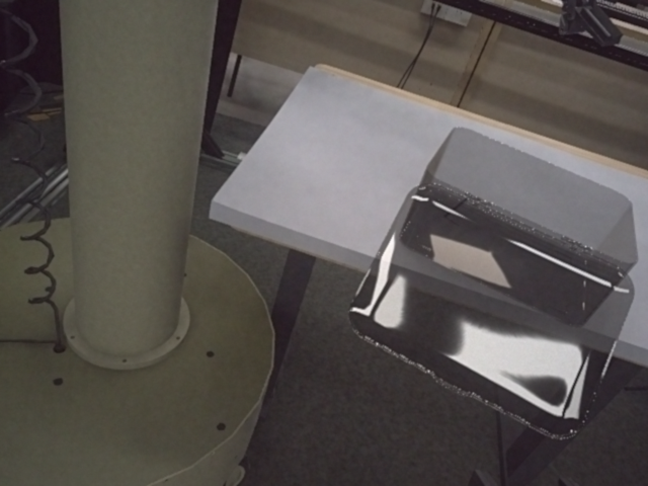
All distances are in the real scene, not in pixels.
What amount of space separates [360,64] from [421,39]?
243mm

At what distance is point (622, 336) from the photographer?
0.590 meters

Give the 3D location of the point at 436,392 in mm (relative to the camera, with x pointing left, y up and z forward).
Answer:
(-290, -383, 1369)

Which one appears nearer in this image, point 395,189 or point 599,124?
point 395,189

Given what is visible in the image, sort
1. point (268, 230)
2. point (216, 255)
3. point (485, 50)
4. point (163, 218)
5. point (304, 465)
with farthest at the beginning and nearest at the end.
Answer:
point (485, 50), point (304, 465), point (216, 255), point (163, 218), point (268, 230)

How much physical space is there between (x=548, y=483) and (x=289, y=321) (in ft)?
2.433

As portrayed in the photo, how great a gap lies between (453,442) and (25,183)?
1.394 metres

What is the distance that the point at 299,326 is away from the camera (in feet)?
4.669

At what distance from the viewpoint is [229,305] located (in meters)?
0.948

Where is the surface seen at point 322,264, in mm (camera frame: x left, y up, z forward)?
(5, -67, 1649)

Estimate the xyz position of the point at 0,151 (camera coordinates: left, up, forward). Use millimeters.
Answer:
(1014, 287, 1673)

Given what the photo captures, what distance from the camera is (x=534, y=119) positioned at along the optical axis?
2.104m

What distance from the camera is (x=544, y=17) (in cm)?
187.4

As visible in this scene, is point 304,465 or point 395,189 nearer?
point 395,189

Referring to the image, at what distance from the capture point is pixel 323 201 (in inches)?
25.53

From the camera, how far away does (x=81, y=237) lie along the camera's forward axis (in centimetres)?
68.1

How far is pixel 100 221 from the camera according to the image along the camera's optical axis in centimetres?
64.9

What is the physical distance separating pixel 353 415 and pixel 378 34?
1.405 meters

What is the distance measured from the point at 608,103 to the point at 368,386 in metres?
1.490

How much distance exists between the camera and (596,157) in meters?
1.062

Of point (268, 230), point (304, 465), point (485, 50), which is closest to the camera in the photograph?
point (268, 230)

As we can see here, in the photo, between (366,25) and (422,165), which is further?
(366,25)

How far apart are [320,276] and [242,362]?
75.9 cm
